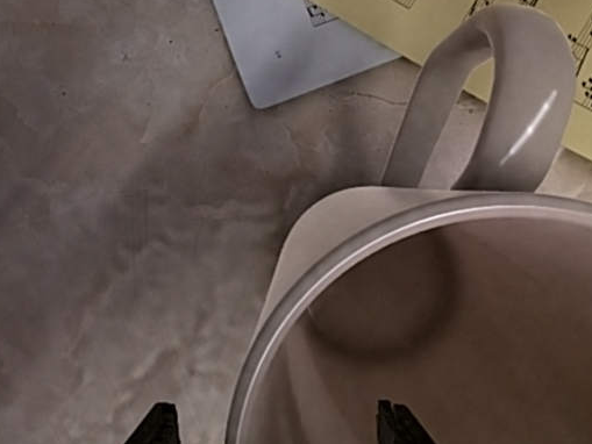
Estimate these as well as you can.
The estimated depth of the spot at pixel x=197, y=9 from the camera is 7 inches.
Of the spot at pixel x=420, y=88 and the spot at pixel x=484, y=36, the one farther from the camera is the spot at pixel x=420, y=88.
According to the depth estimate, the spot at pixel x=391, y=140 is 8 inches from the camera.
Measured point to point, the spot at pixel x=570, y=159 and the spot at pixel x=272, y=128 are 6 inches apart.
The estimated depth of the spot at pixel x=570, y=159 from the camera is 8 inches.
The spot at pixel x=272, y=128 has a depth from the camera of 8 inches.
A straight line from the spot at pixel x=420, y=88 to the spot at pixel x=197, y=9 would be 5 inches long.
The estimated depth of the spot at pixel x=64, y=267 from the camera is 8 inches.
